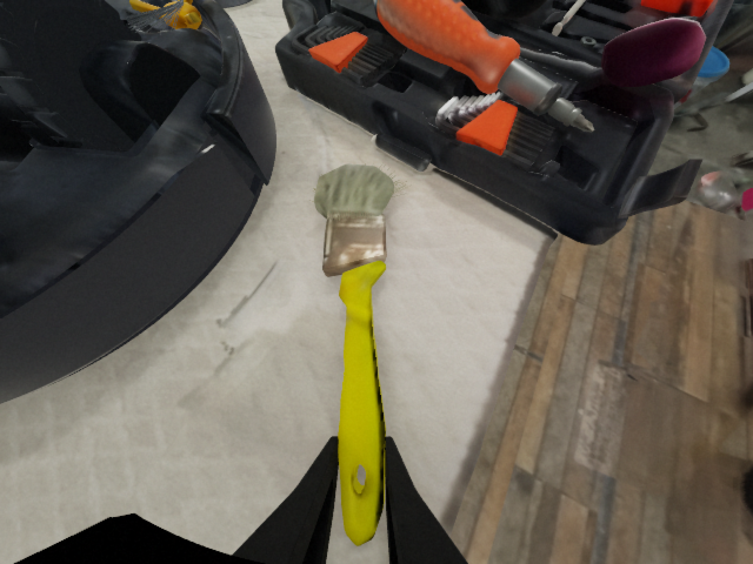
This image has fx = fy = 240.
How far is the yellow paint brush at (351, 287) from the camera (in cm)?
13.0
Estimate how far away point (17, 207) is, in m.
0.094
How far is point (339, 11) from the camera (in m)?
0.212
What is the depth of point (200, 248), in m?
0.136
